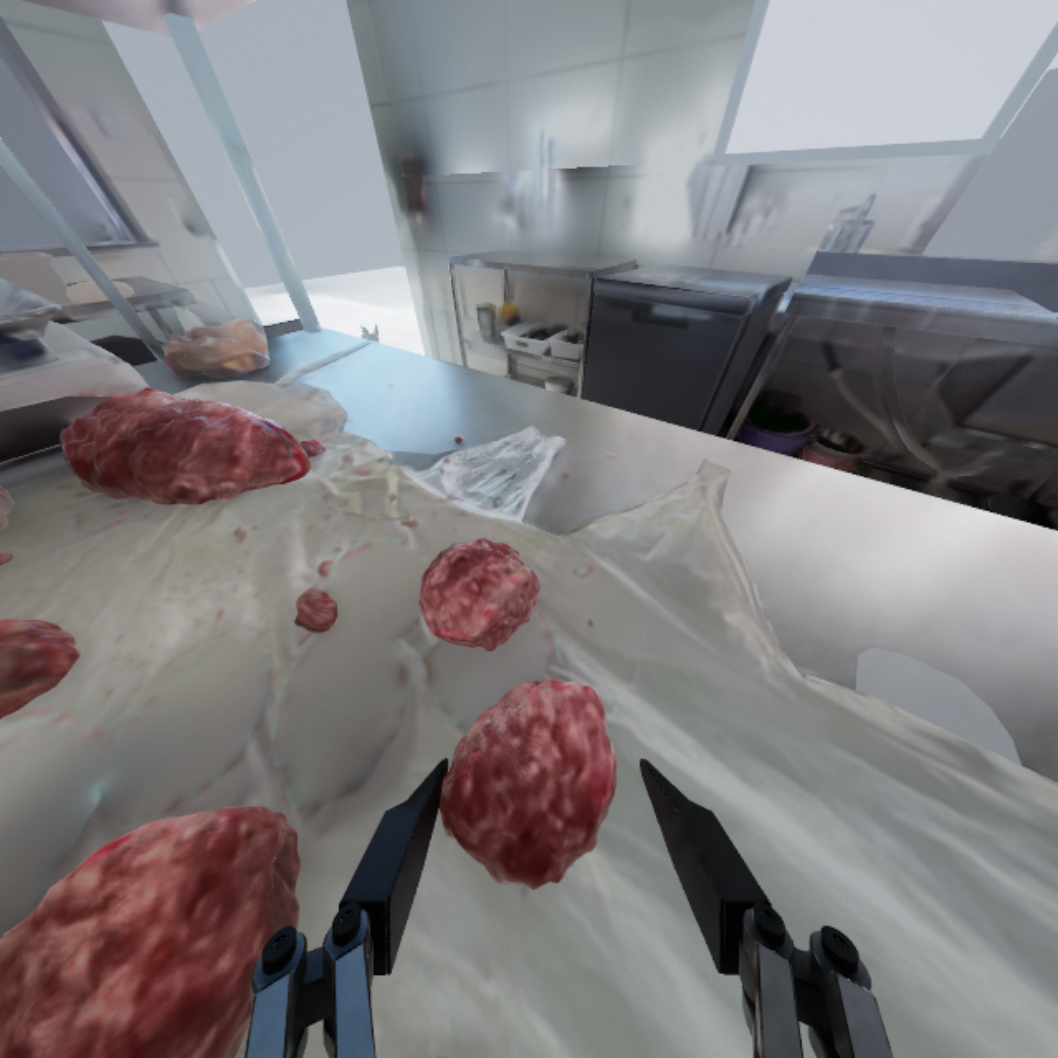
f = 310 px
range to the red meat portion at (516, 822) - 11.2 centimeters
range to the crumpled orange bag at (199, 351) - 51.9 centimeters
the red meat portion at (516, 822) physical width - 6.9 centimeters
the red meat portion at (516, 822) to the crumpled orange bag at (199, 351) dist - 78.9 centimeters
